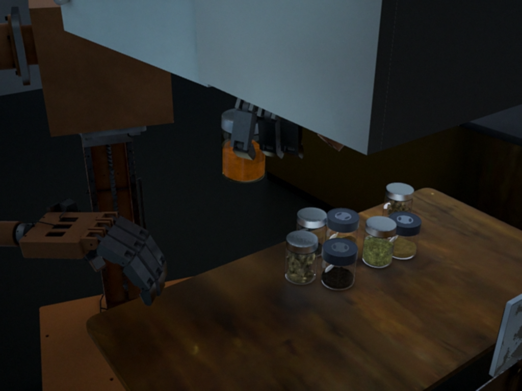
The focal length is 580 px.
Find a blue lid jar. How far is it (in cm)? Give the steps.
Pixel: (333, 278)
Edges: (320, 273), (354, 276)
Apparent size = sqrt((354 - 320)^2 + (276 - 273)^2) = 34 px
Real size: about 8.6 cm
Distance from the camera = focal length * real size / apparent size = 580 * 8.6 / 34 = 146.7 cm
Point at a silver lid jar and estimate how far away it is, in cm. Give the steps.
Pixel: (379, 258)
Edges: (363, 247), (393, 252)
Apparent size = sqrt((393 - 363)^2 + (252 - 247)^2) = 30 px
Real size: about 8.0 cm
Distance from the camera = focal length * real size / apparent size = 580 * 8.0 / 30 = 154.7 cm
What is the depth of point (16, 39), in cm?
125.4
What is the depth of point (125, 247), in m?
1.096
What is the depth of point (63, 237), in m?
1.091
